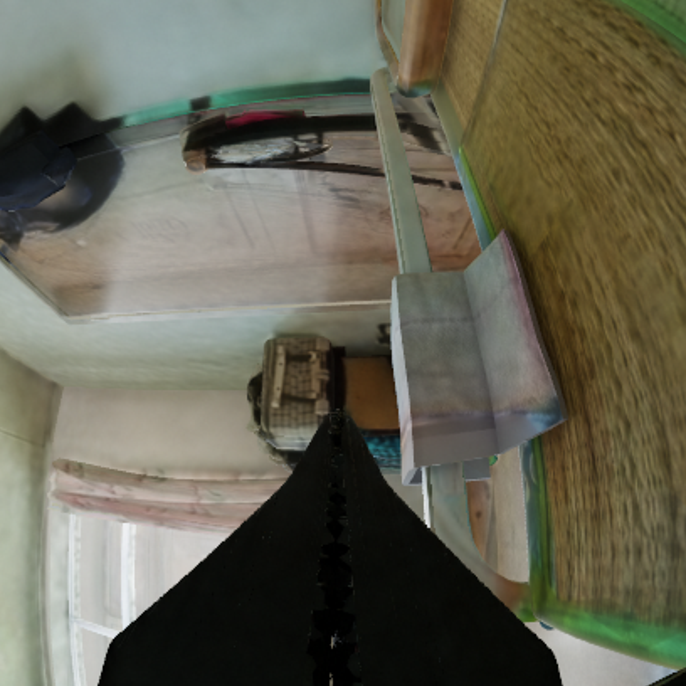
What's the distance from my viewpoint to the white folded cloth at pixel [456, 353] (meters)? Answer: 0.286
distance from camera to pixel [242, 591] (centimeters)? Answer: 3.7
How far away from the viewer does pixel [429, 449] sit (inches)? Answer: 10.1
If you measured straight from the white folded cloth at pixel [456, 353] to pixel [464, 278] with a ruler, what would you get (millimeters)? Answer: 73
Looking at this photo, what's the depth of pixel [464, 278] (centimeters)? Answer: 31.9
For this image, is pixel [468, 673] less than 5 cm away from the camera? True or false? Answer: True
